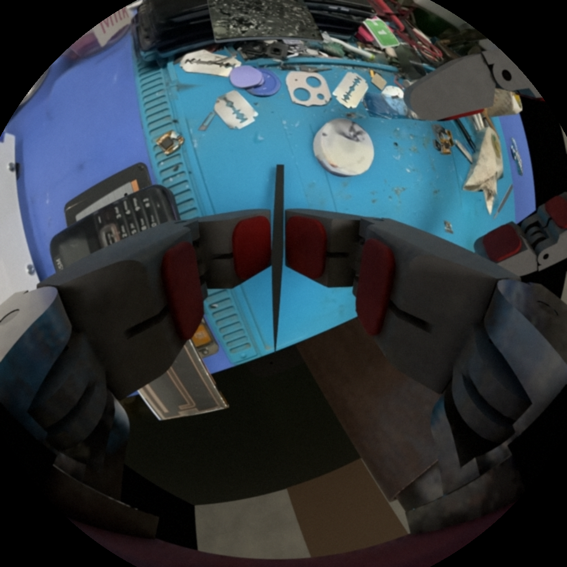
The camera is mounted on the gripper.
The razor blade at (228, 103) lies at roughly 11.7 cm from the camera.
Of the point at (287, 322) and the point at (159, 156), the one with the larger depth is the point at (287, 322).
From where the picture was taken, the blue-purple disc at (266, 87) is about 11.8 cm away.
